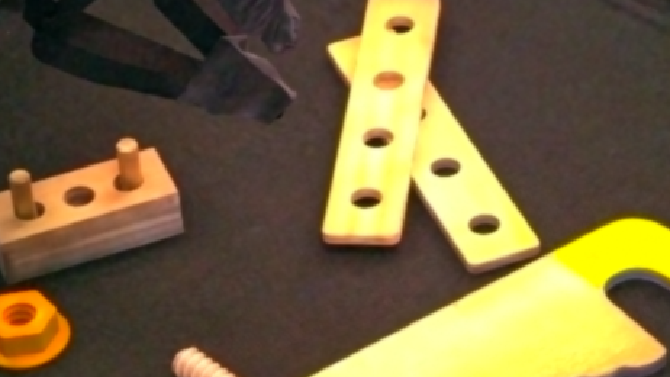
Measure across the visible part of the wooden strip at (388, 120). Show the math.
Real span: about 3.0 cm
Edges: (345, 112), (418, 126)
Span in the image = sqrt((418 - 345)^2 + (126 - 112)^2) = 74 px
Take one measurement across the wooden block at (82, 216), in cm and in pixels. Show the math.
Real span: about 3.6 cm
Edges: (69, 172), (95, 259)
Span in the image = sqrt((95 - 69)^2 + (259 - 172)^2) = 91 px
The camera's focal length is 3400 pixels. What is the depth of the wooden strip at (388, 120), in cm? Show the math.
Distance = focal length * real span / span in the image = 3400 * 3.0 / 74 = 137.8 cm
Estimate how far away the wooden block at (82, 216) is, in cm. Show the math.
Distance = focal length * real span / span in the image = 3400 * 3.6 / 91 = 134.5 cm
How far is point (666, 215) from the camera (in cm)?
128.1
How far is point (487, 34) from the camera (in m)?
1.377
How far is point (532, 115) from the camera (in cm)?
133.4
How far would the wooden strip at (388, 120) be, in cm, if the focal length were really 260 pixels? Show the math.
Distance = focal length * real span / span in the image = 260 * 3.0 / 74 = 10.5 cm
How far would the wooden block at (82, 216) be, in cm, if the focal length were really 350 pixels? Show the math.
Distance = focal length * real span / span in the image = 350 * 3.6 / 91 = 13.8 cm
